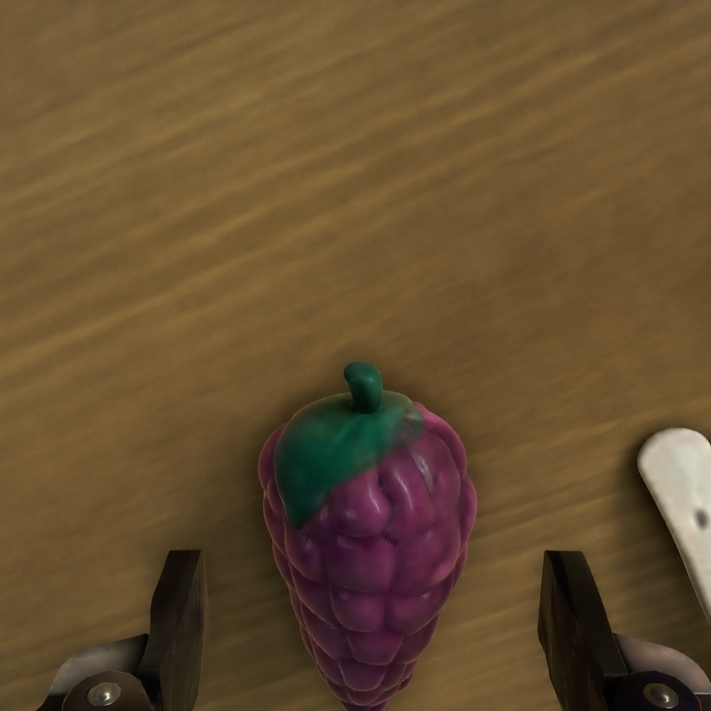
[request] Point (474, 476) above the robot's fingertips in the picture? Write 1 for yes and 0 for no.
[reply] 1
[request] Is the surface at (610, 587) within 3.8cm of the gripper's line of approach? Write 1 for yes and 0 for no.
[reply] 0
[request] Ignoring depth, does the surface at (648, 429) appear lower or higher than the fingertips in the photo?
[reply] higher
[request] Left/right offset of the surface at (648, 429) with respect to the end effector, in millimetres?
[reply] right 67mm
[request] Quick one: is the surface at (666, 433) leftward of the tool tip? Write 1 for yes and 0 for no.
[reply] 0
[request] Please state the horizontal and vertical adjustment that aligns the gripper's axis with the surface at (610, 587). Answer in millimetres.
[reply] right 61mm, then down 24mm
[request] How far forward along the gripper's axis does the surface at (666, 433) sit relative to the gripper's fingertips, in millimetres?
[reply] 28mm
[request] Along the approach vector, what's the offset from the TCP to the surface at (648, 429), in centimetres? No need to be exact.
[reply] 3cm
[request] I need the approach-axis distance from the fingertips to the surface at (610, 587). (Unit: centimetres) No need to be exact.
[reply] 3cm
